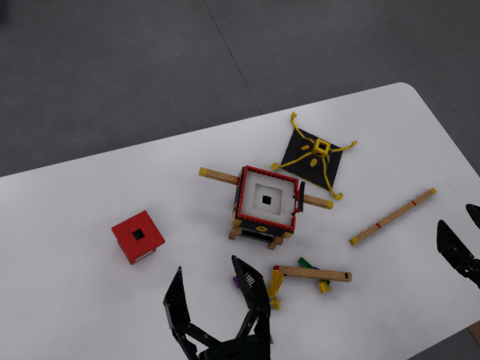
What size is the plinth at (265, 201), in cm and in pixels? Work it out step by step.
Actual span ≈ 13.3 cm
Opposite edges: (235, 194), (302, 211)
Apparent span = √((302 - 235)² + (211 - 194)²) = 69 px
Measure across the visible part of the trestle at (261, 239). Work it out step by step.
Actual span ≈ 10.2 cm
Opposite edges: (230, 232), (281, 244)
Apparent span = √((281 - 230)² + (244 - 232)²) = 52 px
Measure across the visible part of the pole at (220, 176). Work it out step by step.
Actual span ≈ 8.3 cm
Opposite edges: (199, 171), (239, 181)
Apparent span = √((239 - 199)² + (181 - 171)²) = 41 px
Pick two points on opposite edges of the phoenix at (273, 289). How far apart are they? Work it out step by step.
Actual span ≈ 6.7 cm
Opposite edges: (271, 305), (276, 270)
Apparent span = √((276 - 271)² + (305 - 270)²) = 35 px
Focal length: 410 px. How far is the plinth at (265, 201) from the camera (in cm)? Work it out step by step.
Depth = focal length · actual span / apparent span = 410 · 13.3 / 69 = 79.0 cm
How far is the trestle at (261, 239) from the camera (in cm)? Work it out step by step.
Depth = focal length · actual span / apparent span = 410 · 10.2 / 52 = 80.4 cm
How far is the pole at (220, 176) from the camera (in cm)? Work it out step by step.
Depth = focal length · actual span / apparent span = 410 · 8.3 / 41 = 83.0 cm
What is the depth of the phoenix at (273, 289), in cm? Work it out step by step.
Depth = focal length · actual span / apparent span = 410 · 6.7 / 35 = 78.5 cm
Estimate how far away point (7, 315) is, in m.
0.690
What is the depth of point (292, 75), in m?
2.201
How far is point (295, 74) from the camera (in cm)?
220.8
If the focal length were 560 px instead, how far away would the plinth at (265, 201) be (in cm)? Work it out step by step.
Depth = focal length · actual span / apparent span = 560 · 13.3 / 69 = 107.9 cm
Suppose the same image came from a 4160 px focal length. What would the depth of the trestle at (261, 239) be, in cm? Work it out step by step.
Depth = focal length · actual span / apparent span = 4160 · 10.2 / 52 = 816.0 cm
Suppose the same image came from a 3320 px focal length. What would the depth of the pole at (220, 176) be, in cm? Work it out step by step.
Depth = focal length · actual span / apparent span = 3320 · 8.3 / 41 = 672.1 cm
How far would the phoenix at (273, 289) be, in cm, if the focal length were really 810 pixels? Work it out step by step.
Depth = focal length · actual span / apparent span = 810 · 6.7 / 35 = 155.1 cm
